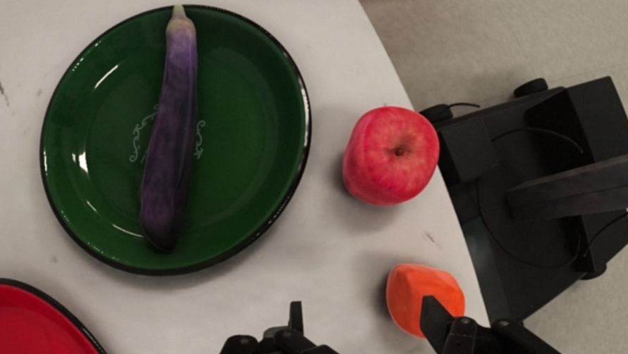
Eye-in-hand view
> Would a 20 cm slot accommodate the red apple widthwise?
yes
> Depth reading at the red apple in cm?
23.0 cm
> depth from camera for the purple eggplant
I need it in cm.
23.8 cm
